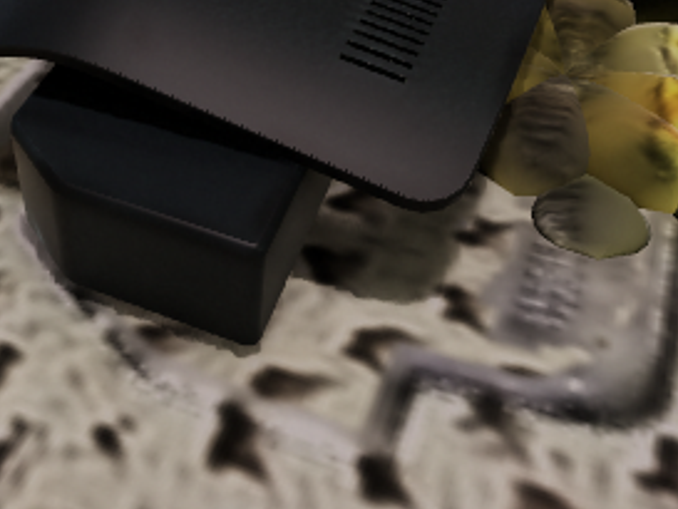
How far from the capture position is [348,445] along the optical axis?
0.434 ft

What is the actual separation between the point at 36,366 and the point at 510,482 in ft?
0.229

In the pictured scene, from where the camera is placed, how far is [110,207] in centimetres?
13.2

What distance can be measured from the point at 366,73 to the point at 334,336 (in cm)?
4.1

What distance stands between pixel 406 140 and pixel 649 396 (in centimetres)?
5.1

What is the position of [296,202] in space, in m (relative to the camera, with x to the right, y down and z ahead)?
(-0.007, -0.008, 0.142)

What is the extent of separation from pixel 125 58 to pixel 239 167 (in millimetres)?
25

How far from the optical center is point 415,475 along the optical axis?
13.0 centimetres

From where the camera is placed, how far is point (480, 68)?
155 mm

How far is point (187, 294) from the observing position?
139 mm

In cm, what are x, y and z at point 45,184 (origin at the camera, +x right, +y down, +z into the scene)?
(-4.4, -1.1, 13.6)

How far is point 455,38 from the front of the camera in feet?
0.521

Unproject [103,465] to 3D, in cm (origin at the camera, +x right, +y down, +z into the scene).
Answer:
(-3.2, 2.9, 12.5)

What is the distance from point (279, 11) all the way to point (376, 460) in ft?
0.237

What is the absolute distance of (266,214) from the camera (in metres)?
0.133

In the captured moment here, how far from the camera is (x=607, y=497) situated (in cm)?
13.2

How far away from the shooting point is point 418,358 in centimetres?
14.5
